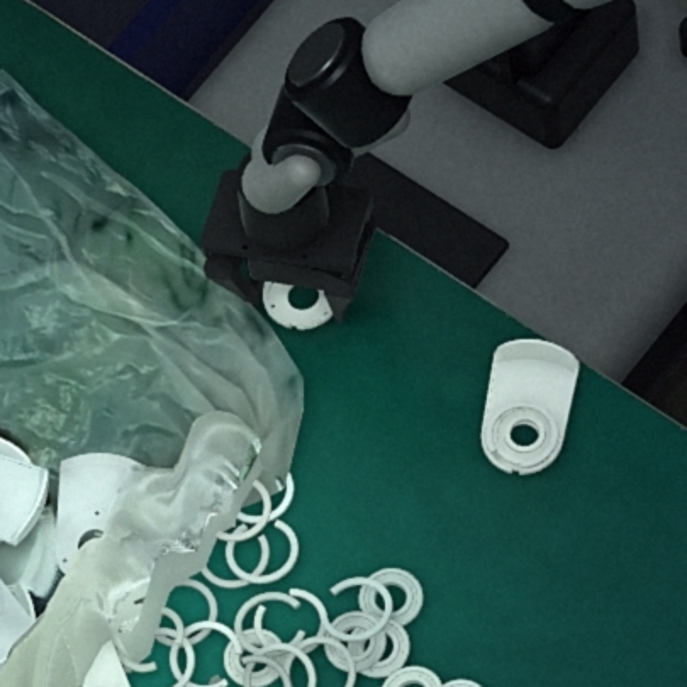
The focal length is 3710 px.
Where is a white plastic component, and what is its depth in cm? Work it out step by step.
Position in the image: (540, 374)
Edges: (518, 471), (539, 341)
Apparent span = sqrt((539 - 518)**2 + (471 - 341)**2) = 132 px
Physical span ~ 8.9 cm
Distance = focal length * physical span / apparent span = 3710 * 8.9 / 132 = 250.1 cm
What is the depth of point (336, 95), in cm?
226.1
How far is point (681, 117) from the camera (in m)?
3.223
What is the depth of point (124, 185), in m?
2.552
